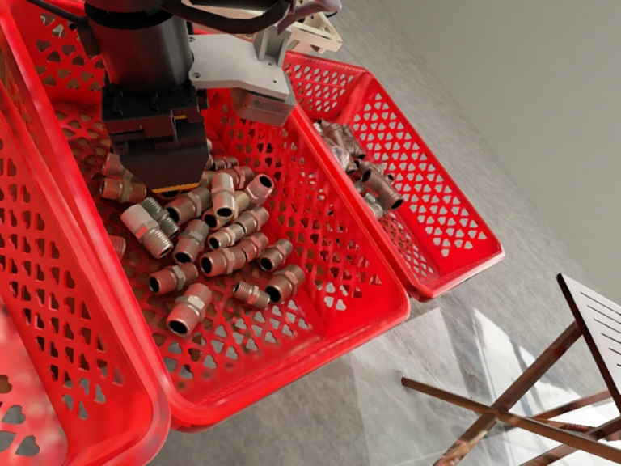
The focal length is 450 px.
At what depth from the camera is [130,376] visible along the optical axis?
8.79 inches

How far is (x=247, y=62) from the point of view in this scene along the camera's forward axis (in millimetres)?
320

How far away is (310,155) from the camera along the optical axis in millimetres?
442

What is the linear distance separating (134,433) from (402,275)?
0.894ft

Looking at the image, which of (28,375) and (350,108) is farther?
(350,108)

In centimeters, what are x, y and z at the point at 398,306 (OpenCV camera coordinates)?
(7.6, 6.3, 38.8)

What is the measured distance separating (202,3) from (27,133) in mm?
126

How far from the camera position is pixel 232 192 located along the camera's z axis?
0.41 meters

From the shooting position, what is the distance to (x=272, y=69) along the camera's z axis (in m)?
0.33

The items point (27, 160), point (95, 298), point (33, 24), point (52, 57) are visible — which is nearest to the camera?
point (95, 298)

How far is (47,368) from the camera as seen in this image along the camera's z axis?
267 millimetres

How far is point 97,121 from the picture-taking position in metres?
0.42

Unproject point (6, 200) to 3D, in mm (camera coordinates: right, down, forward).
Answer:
(-182, -20, 269)

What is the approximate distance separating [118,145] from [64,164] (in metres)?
0.04

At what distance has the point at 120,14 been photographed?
0.859ft

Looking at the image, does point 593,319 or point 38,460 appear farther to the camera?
point 593,319

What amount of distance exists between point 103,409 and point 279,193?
0.904 ft

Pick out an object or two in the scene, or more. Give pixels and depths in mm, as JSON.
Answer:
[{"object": "red basket", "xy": [382, 315], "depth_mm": 394}, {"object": "wooden folding table", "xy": [582, 303], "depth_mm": 1009}, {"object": "straight fitting", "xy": [226, 206], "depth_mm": 399}]
